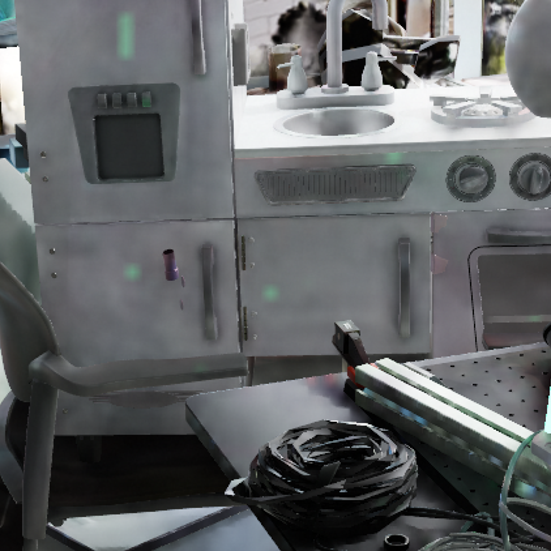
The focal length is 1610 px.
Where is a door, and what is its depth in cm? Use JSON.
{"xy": [324, 270], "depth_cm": 202.5}
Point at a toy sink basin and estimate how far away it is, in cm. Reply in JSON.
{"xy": [320, 119], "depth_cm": 213.0}
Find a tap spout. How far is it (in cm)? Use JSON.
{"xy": [337, 7], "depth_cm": 211.9}
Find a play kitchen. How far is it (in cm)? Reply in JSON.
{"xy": [364, 174], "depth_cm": 197.2}
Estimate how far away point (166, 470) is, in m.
2.14
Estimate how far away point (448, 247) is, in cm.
199.6
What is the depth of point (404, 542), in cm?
132.2
